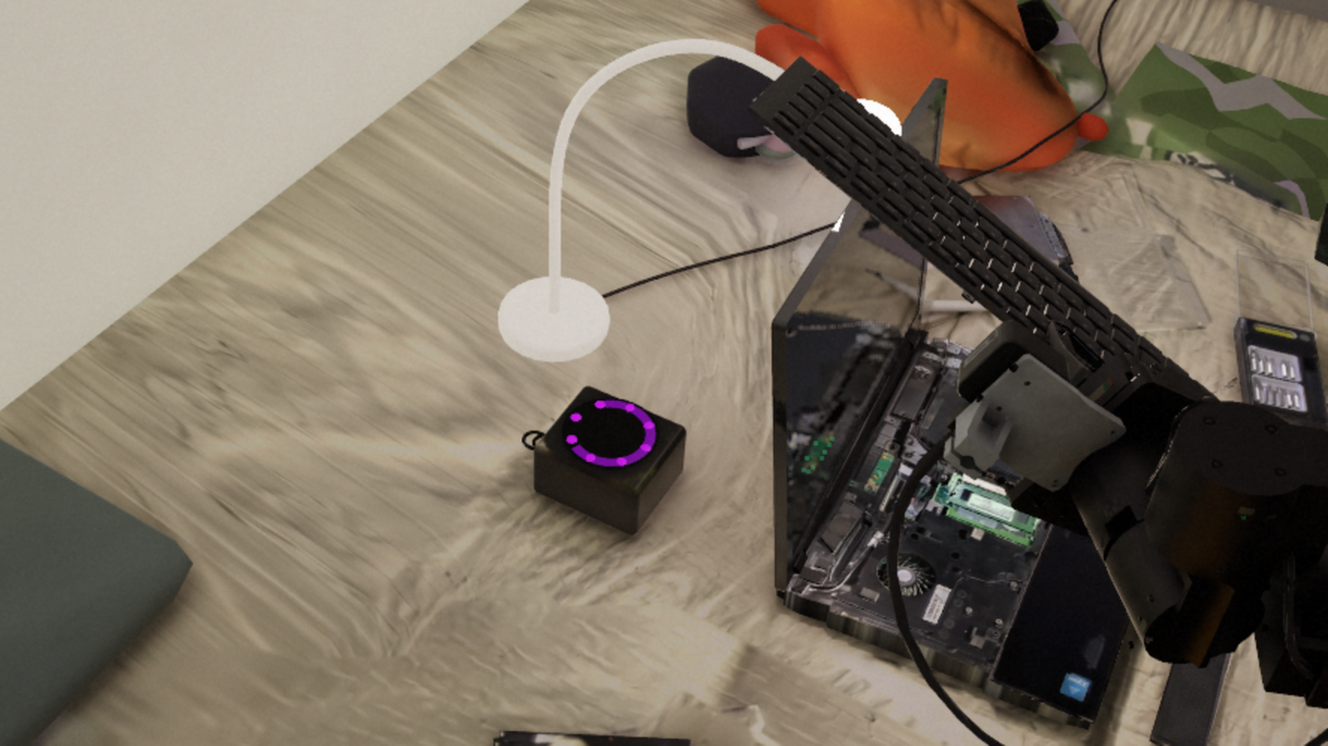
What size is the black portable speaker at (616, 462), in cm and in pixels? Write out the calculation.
Real size: about 10.9 cm
Opposite edges: (547, 430), (670, 487)
Size in pixels = sqrt((670 - 547)^2 + (487 - 430)^2) = 136 px
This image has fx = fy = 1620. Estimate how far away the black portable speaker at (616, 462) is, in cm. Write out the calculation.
Depth = focal length * real size / size in pixels = 1620 * 10.9 / 136 = 129.8 cm
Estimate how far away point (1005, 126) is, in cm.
161.3
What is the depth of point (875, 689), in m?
1.176
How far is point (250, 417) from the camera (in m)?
1.367
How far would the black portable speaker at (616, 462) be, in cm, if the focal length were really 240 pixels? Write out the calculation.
Depth = focal length * real size / size in pixels = 240 * 10.9 / 136 = 19.2 cm
